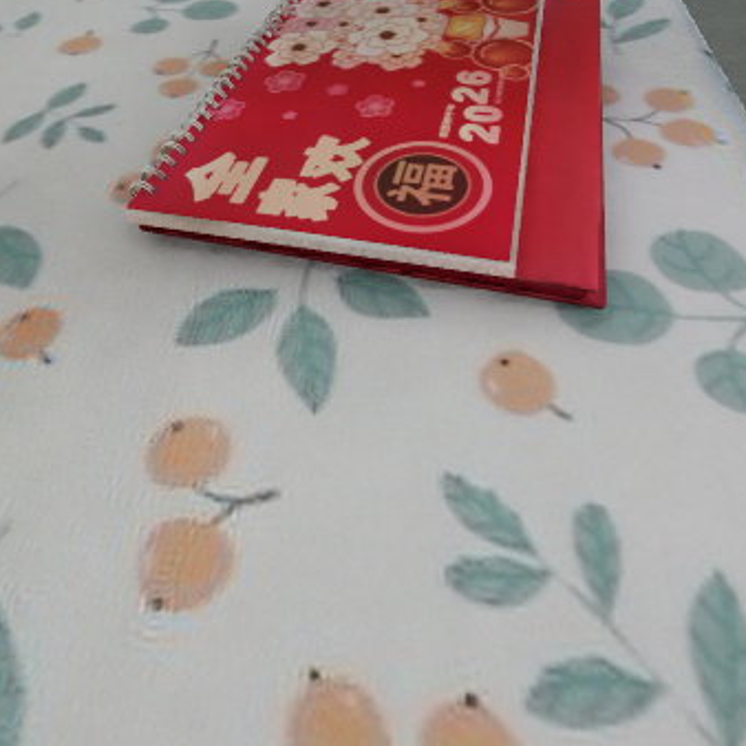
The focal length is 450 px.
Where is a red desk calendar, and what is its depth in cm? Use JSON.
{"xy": [418, 171], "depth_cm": 16.7}
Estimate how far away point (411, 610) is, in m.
0.11
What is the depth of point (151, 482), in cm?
12.6
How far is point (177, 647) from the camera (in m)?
0.10
